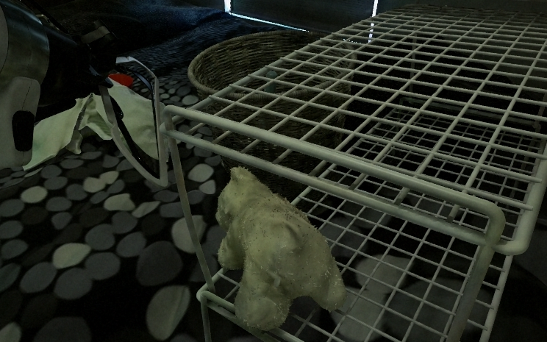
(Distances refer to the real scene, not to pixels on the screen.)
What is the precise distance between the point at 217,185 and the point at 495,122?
2.458 feet

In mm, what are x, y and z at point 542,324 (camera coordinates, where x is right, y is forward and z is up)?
(317, 475, -181)

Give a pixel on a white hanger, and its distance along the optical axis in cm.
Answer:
[120, 145], 37.8 cm

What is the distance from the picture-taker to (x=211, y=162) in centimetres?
88.5

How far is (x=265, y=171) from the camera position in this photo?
2.144 feet

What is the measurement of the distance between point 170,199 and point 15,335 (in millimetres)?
324

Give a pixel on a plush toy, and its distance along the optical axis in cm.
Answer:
(280, 233), 33.6 cm

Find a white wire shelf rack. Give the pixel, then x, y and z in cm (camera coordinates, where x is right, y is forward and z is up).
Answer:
(278,332), at (0.4, 34.1, -13.7)

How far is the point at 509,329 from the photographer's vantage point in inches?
17.99

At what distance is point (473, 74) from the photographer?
102.5cm

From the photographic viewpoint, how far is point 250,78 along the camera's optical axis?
0.379 m

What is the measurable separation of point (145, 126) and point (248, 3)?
119.6 cm

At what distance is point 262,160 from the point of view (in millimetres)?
255

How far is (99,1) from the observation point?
1695mm

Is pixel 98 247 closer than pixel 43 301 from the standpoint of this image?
No

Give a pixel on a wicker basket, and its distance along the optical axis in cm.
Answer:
(198,80), 65.7 cm

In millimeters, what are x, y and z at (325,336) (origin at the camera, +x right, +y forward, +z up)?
(66, 513, -211)

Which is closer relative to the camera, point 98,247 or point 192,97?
point 98,247

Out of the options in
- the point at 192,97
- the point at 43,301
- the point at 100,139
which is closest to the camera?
the point at 43,301

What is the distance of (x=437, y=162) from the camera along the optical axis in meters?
0.913

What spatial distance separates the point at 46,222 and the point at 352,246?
52.7cm
